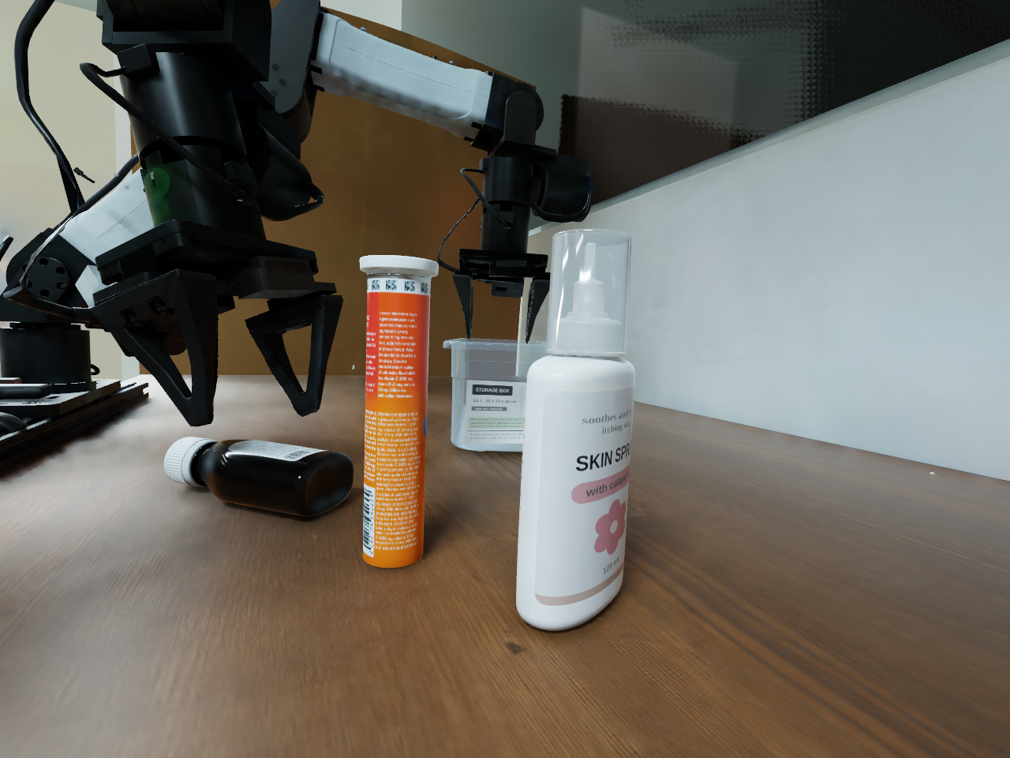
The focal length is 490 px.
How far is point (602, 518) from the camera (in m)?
0.179
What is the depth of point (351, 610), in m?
0.184
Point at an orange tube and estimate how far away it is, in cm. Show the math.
Location: (387, 388)
Edge pixels: (394, 569), (398, 274)
Apparent span = √((398 − 394)² + (569 − 274)²) = 295 px
True span ≈ 12.9 cm
Distance from the camera = focal length × true span / apparent span = 490 × 12.9 / 295 = 21.4 cm
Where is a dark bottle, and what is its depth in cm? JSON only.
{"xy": [293, 485], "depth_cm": 25.6}
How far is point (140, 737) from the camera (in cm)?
12.4
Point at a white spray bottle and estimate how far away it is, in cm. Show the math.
Location: (560, 499)
Edge pixels: (566, 629), (582, 355)
Apparent span = √((582 − 566)² + (629 − 355)²) = 274 px
True span ≈ 9.7 cm
Distance from the camera = focal length × true span / apparent span = 490 × 9.7 / 274 = 17.3 cm
